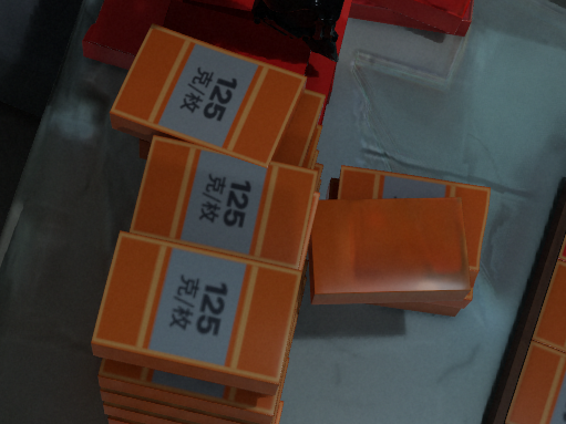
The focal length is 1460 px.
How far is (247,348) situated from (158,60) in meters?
0.314

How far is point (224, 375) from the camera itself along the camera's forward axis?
118.3cm

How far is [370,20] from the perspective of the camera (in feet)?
5.806

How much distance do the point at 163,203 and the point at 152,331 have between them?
164 mm

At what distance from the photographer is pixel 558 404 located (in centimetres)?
159.4

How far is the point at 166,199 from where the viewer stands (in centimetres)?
130.4

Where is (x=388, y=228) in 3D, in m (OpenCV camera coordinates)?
(0.104, 0.016, 1.449)

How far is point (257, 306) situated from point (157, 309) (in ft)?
0.264

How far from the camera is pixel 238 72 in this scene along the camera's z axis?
53.16 inches

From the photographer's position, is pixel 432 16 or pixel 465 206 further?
pixel 432 16

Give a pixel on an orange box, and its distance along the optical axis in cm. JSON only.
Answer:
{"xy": [220, 116], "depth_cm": 133.3}

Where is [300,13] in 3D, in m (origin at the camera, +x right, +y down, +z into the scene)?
(0.017, -0.189, 1.388)

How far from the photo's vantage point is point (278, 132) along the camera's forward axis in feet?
4.372

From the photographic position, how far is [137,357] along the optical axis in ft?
3.882

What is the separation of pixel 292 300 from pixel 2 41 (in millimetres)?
1058

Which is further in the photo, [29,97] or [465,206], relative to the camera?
[29,97]

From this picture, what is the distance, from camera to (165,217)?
1.299 m
